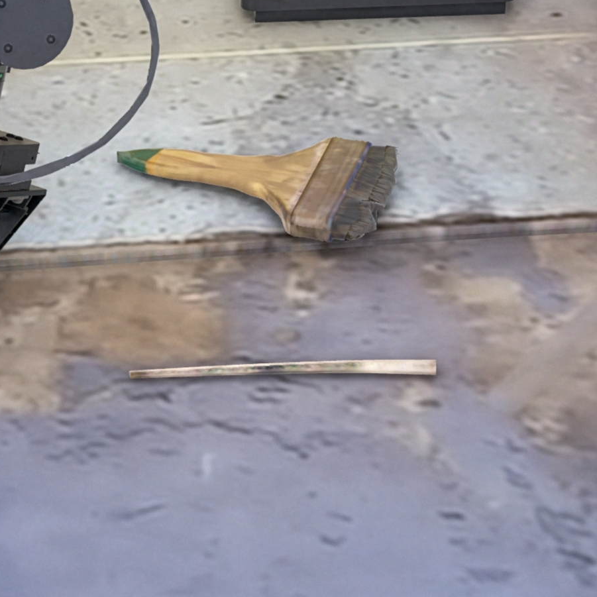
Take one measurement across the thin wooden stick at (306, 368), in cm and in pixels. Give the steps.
Real size: about 18.0 cm
Endpoints: (135, 370), (435, 367)
Size in the image = sqrt((435 - 135)^2 + (370 - 367)^2) = 300 px
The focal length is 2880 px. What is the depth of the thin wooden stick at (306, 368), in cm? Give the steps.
Depth = focal length * real size / size in the image = 2880 * 18.0 / 300 = 172.8 cm
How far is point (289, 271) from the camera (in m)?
1.82
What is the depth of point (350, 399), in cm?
170.7
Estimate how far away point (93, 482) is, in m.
1.64
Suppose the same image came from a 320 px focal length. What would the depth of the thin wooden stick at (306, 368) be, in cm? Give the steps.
Depth = focal length * real size / size in the image = 320 * 18.0 / 300 = 19.2 cm
